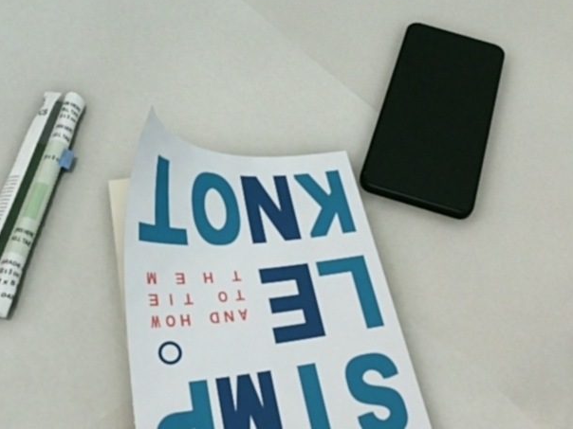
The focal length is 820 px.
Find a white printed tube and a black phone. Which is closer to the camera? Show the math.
White printed tube: at (9, 225), depth ≈ 45.7 cm
Black phone: at (420, 143), depth ≈ 52.0 cm
Compare the depths: 45.7 < 52.0
Answer: white printed tube
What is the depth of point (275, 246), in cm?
45.3
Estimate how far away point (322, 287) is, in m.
0.444
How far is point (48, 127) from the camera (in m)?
0.500
